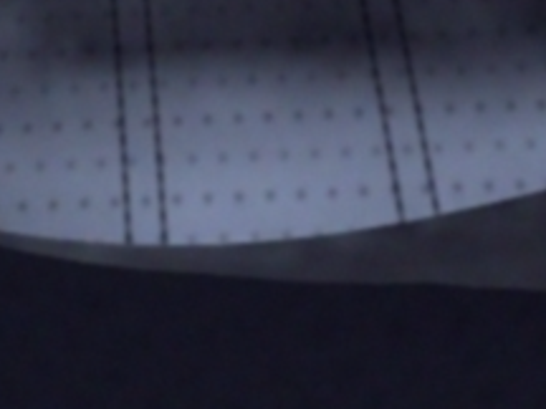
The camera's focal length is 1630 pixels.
### As seen in the photo, which lies farther from the camera: point <246, 294> or point <44, 198>?
point <44, 198>

### As seen in the photo, which lies farther from the camera: point <532, 200> or point <256, 13>?
point <256, 13>

### Distance of point <16, 175> from the lens? Give it in mm. Number only.
112

### What distance separates point <21, 119> from the camera? Give it in mm. Number only.
114

### Let me know whether point <441, 137> is farther from the camera than 220 mm. Reply YES or NO.
NO

